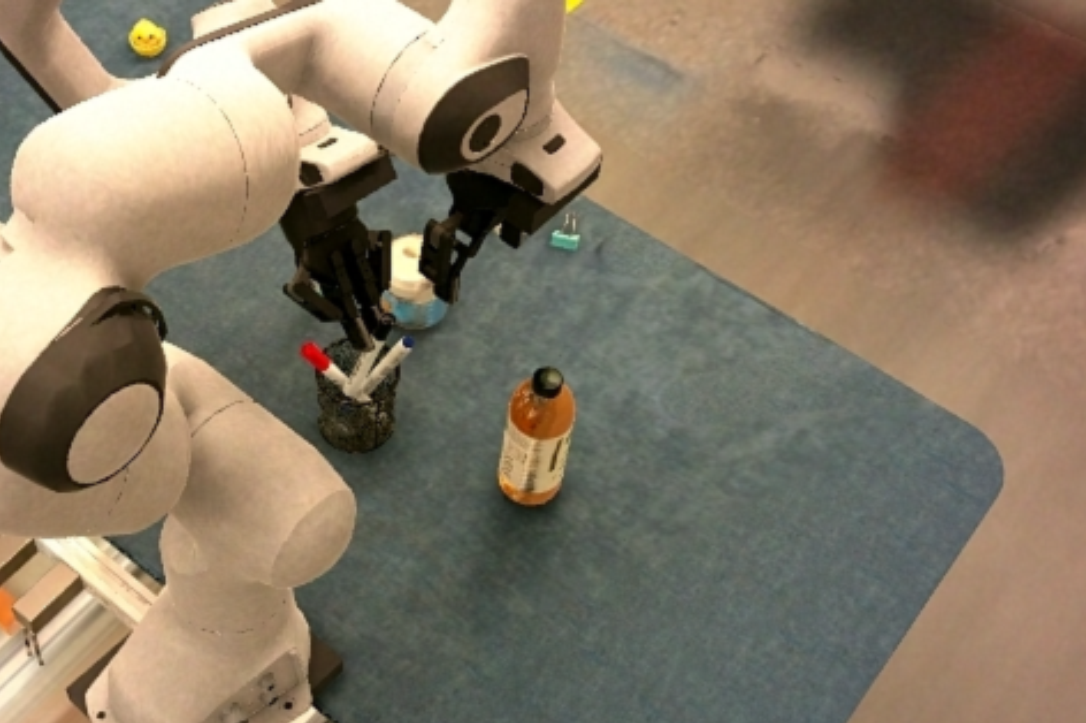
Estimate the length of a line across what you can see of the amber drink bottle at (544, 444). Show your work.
Physical span ≈ 6.5 cm
Edges: (504, 436), (568, 449)
Span in pixels = √((568 − 504)² + (449 − 436)²) = 65 px
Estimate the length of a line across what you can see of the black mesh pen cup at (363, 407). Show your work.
Physical span ≈ 7.9 cm
Edges: (320, 410), (395, 406)
Span in pixels = √((395 − 320)² + (410 − 406)²) = 75 px
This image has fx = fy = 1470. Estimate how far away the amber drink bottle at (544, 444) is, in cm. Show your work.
Depth = focal length × physical span / span in pixels = 1470 × 6.5 / 65 = 147.0 cm
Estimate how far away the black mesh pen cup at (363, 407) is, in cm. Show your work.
Depth = focal length × physical span / span in pixels = 1470 × 7.9 / 75 = 154.8 cm
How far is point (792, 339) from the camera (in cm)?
168.5
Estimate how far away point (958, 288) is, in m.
2.715
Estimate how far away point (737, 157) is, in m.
2.898
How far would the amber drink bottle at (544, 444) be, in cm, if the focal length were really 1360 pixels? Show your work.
Depth = focal length × physical span / span in pixels = 1360 × 6.5 / 65 = 136.0 cm
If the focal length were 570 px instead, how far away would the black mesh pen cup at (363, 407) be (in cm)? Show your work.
Depth = focal length × physical span / span in pixels = 570 × 7.9 / 75 = 60.0 cm
